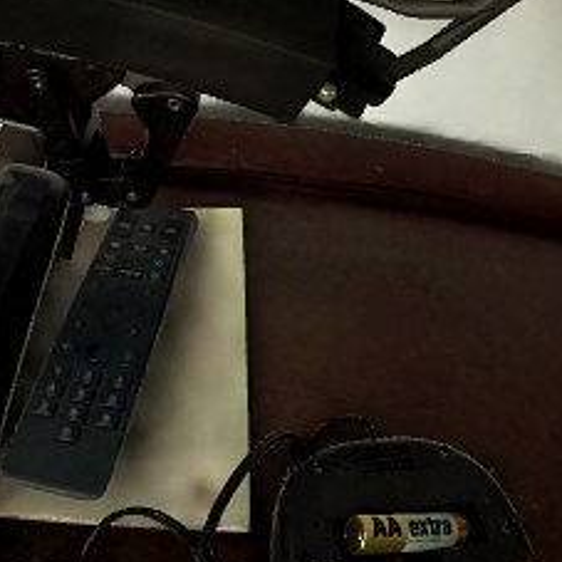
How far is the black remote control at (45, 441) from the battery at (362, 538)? approximately 12.3 centimetres
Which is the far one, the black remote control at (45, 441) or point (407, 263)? point (407, 263)
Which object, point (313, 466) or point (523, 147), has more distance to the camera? point (523, 147)
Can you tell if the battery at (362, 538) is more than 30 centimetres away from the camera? no
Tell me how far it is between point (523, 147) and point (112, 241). approximately 31.3 centimetres
